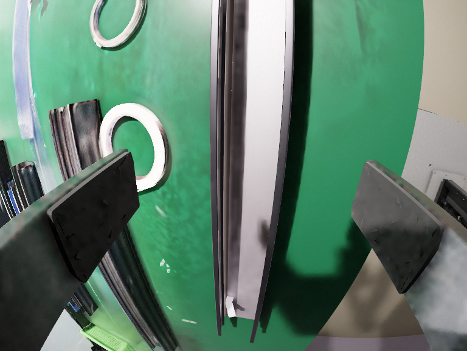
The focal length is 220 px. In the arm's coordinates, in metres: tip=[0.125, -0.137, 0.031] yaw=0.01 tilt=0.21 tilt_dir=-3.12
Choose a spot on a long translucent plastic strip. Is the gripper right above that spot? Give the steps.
Long translucent plastic strip: at (47, 172)
Spot straight below the gripper: (274, 126)
Error right in the picture ≈ -0.418 m
Error up in the picture ≈ -0.099 m
Picture right, in the arm's axes = (cos(yaw), sin(yaw)) = (cos(0.01), sin(0.01)) = (1.000, 0.010)
Picture up, in the arm's axes = (-sin(yaw), cos(yaw)) = (-0.010, 1.000)
Move = error right · picture right + error up · picture up = -0.418 · (1.000, 0.010) + (-0.099) · (-0.010, 1.000) = (-0.417, -0.103) m
New position = tip + move = (0.125, -0.137) + (-0.417, -0.103) = (-0.292, -0.240) m
Length of the move = √((-0.417)² + (-0.103)²) = 0.430 m
Lined up (within 0.02 m)? 0.430 ≥ 0.02, so no
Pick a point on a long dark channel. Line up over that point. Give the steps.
Long dark channel: at (239, 254)
Spot straight below the gripper: (274, 126)
Error right in the picture ≈ -0.026 m
Error up in the picture ≈ -0.154 m
Picture right, in the arm's axes = (cos(yaw), sin(yaw)) = (cos(0.01), sin(0.01)) = (1.000, 0.010)
Picture up, in the arm's axes = (-sin(yaw), cos(yaw)) = (-0.010, 1.000)
Move = error right · picture right + error up · picture up = -0.026 · (1.000, 0.010) + (-0.154) · (-0.010, 1.000) = (-0.024, -0.154) m
New position = tip + move = (0.125, -0.137) + (-0.024, -0.154) = (0.101, -0.291) m
Length of the move = √((-0.024)² + (-0.154)²) = 0.156 m
Lined up before the move (within 0.02 m)? 0.156 ≥ 0.02, so no
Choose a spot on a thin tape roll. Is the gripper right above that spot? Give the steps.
Thin tape roll: at (98, 5)
Spot straight below the gripper: (274, 126)
Error right in the picture ≈ -0.211 m
Error up in the picture ≈ 0.151 m
Picture right, in the arm's axes = (cos(yaw), sin(yaw)) = (cos(0.01), sin(0.01)) = (1.000, 0.010)
Picture up, in the arm's axes = (-sin(yaw), cos(yaw)) = (-0.010, 1.000)
Move = error right · picture right + error up · picture up = -0.211 · (1.000, 0.010) + 0.151 · (-0.010, 1.000) = (-0.213, 0.149) m
New position = tip + move = (0.125, -0.137) + (-0.213, 0.149) = (-0.088, 0.012) m
Length of the move = √((-0.213)² + 0.149²) = 0.260 m
Lined up (within 0.02 m)? 0.260 ≥ 0.02, so no
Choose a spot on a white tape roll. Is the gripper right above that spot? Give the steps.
White tape roll: at (154, 125)
Spot straight below the gripper: (274, 126)
Error right in the picture ≈ -0.120 m
Error up in the picture ≈ -0.005 m
Picture right, in the arm's axes = (cos(yaw), sin(yaw)) = (cos(0.01), sin(0.01)) = (1.000, 0.010)
Picture up, in the arm's axes = (-sin(yaw), cos(yaw)) = (-0.010, 1.000)
Move = error right · picture right + error up · picture up = -0.120 · (1.000, 0.010) + (-0.005) · (-0.010, 1.000) = (-0.120, -0.006) m
New position = tip + move = (0.125, -0.137) + (-0.120, -0.006) = (0.005, -0.143) m
Length of the move = √((-0.120)² + (-0.006)²) = 0.120 m
Lined up (within 0.02 m)? 0.120 ≥ 0.02, so no
